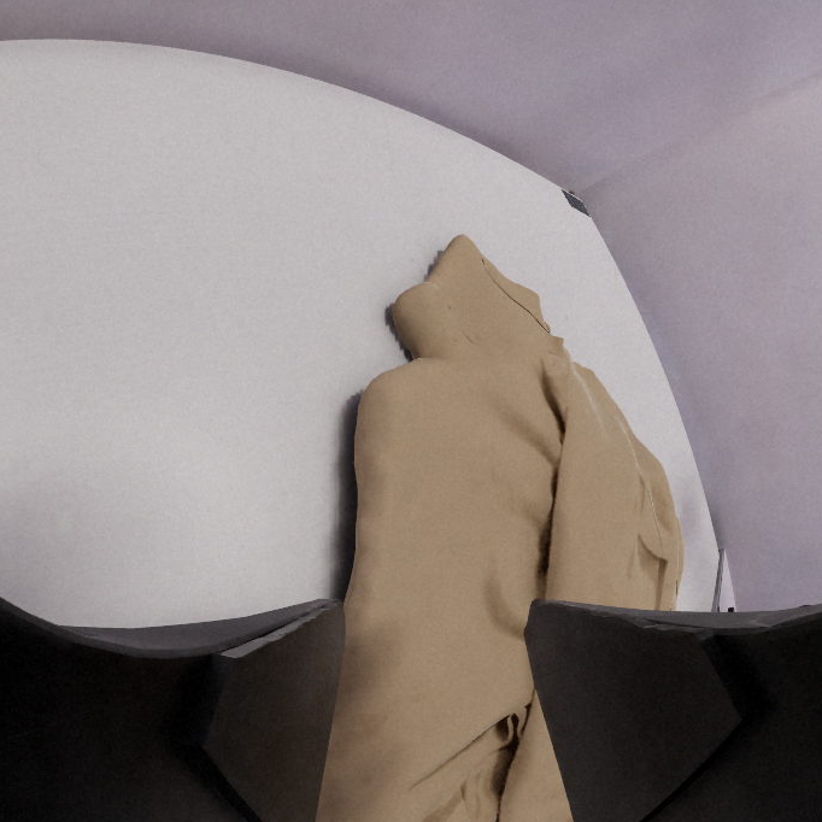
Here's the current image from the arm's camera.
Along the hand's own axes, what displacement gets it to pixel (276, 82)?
Left: 89 mm, up: 180 mm, forward: 230 mm

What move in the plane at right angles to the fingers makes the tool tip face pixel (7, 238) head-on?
Left: 142 mm, up: 89 mm

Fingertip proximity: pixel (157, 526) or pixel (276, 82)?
Pixel (157, 526)

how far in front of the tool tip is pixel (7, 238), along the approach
About 53 mm

